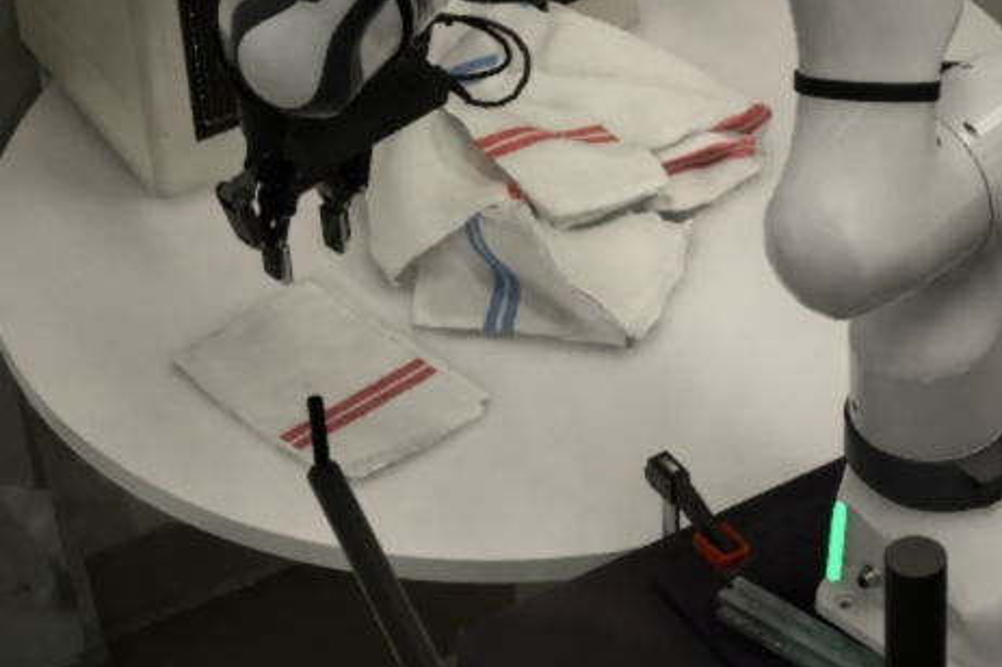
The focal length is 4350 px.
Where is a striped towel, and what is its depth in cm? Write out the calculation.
Pixel: (706, 141)
Edges: (541, 68), (746, 179)
Apparent size = √((746 - 541)² + (179 - 68)²) = 233 px
Real size ≈ 19.5 cm
Depth = focal length · real size / apparent size = 4350 · 19.5 / 233 = 364.1 cm
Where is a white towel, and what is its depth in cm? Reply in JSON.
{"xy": [386, 377], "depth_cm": 343.1}
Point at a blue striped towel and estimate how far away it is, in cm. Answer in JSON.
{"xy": [617, 267], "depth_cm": 348.5}
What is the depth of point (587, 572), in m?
3.156
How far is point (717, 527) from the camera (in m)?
3.138
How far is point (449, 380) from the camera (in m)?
3.425
